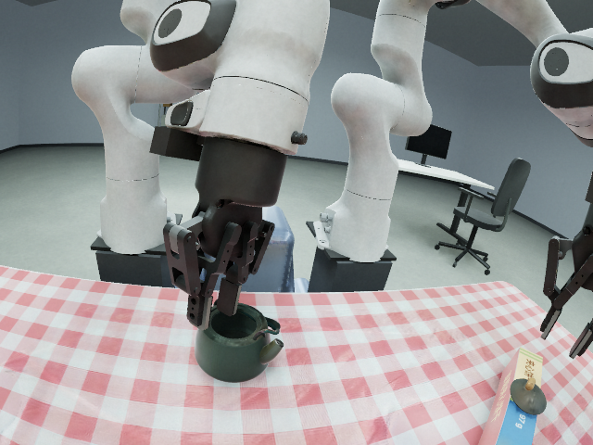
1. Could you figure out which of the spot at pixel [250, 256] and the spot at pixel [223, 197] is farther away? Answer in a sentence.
Between the spot at pixel [250, 256] and the spot at pixel [223, 197], the greater distance from the camera belongs to the spot at pixel [250, 256].
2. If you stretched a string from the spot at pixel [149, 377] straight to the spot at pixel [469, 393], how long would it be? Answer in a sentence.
The direct distance between the spot at pixel [149, 377] and the spot at pixel [469, 393] works out to 15.7 in.
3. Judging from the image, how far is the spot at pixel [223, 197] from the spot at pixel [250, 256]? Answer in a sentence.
Between the spot at pixel [223, 197] and the spot at pixel [250, 256], the distance is 3.1 in.
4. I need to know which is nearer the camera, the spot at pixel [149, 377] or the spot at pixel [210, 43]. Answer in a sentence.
For the spot at pixel [149, 377] versus the spot at pixel [210, 43], closer to the camera is the spot at pixel [210, 43].
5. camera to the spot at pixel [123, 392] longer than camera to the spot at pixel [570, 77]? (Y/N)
Y
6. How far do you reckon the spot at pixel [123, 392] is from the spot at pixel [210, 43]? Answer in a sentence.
distance from the spot at pixel [123, 392] to the spot at pixel [210, 43] is roughly 13.8 in
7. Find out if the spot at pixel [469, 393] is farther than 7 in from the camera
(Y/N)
Y
